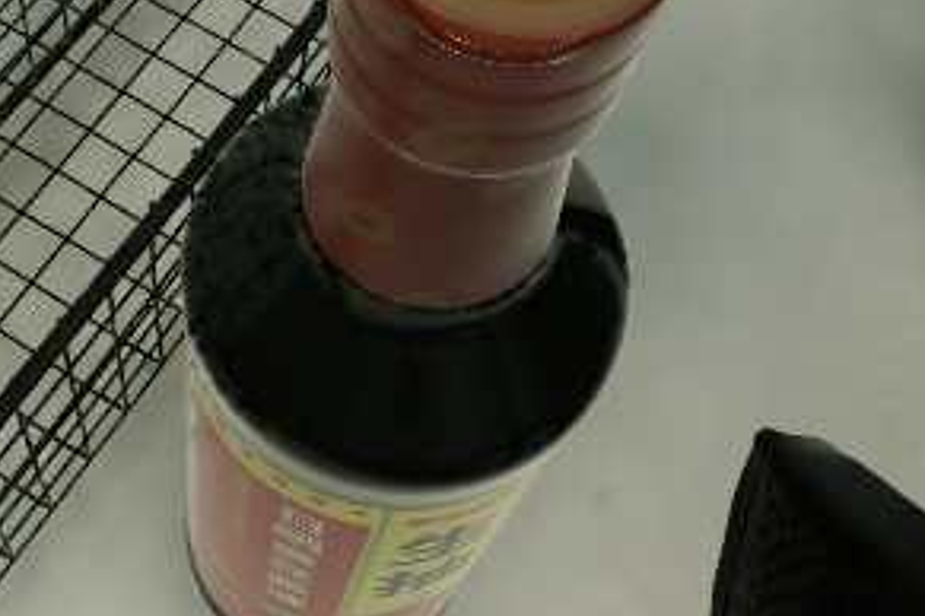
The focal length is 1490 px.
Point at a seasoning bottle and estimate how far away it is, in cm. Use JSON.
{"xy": [392, 385], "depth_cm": 18.7}
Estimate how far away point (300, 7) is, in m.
0.421
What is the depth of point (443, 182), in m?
0.156
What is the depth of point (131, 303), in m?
0.377
